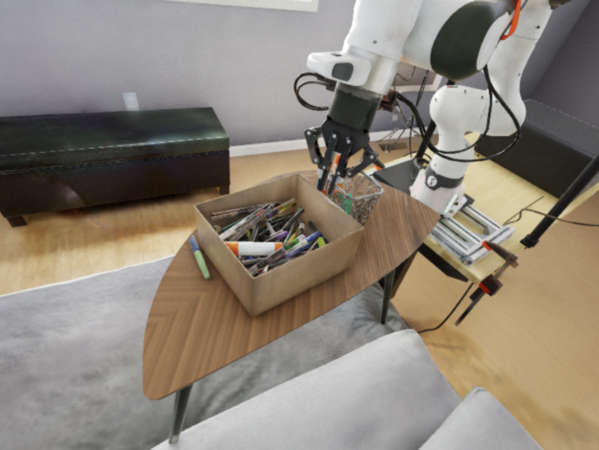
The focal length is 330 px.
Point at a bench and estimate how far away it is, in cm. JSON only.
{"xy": [133, 163], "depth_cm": 182.4}
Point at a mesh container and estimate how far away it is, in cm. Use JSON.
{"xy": [357, 216], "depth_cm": 71.1}
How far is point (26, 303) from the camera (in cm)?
103.4
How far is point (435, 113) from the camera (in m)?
0.92
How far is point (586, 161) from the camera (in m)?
1.25
